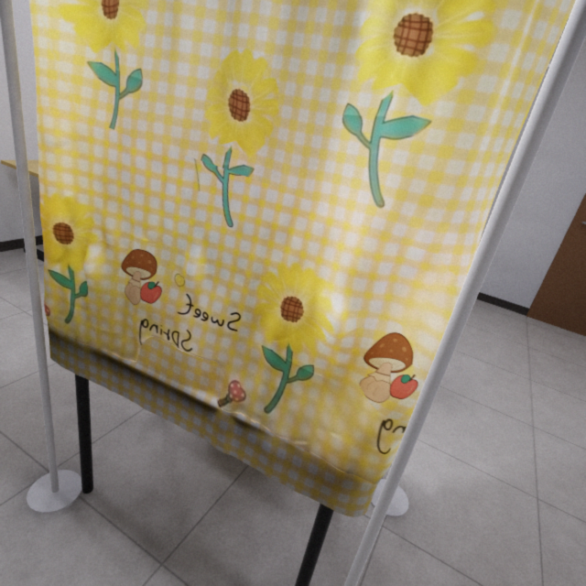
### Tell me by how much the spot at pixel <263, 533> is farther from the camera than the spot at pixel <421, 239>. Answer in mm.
771 millimetres.

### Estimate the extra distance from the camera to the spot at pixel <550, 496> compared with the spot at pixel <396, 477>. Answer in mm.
1131 millimetres.

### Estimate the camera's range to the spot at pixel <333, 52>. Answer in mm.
707 millimetres.

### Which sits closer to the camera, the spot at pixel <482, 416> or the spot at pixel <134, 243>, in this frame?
The spot at pixel <134, 243>.

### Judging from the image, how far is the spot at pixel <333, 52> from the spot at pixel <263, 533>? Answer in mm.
1552 millimetres.

